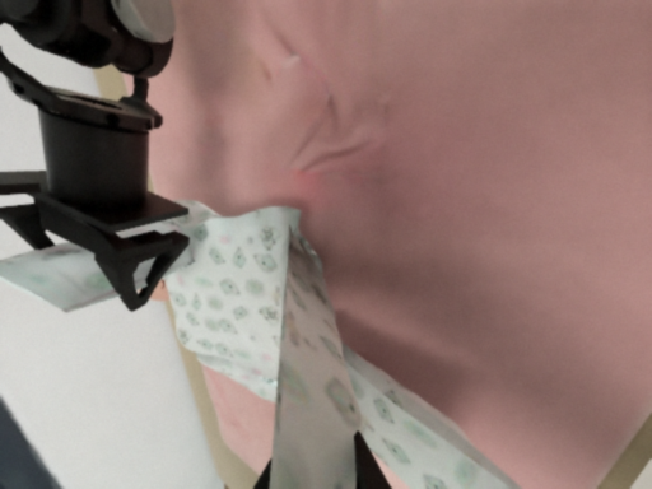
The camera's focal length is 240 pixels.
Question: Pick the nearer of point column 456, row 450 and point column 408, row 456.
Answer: point column 456, row 450

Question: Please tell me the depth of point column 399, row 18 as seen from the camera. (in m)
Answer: 0.175 m

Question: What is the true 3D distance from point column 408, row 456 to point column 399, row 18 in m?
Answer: 0.342 m

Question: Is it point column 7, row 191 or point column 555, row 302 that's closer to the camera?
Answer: point column 7, row 191

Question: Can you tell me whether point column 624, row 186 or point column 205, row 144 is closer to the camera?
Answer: point column 624, row 186

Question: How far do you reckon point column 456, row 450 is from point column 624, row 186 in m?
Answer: 0.199 m

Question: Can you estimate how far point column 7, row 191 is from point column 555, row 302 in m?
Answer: 0.360 m

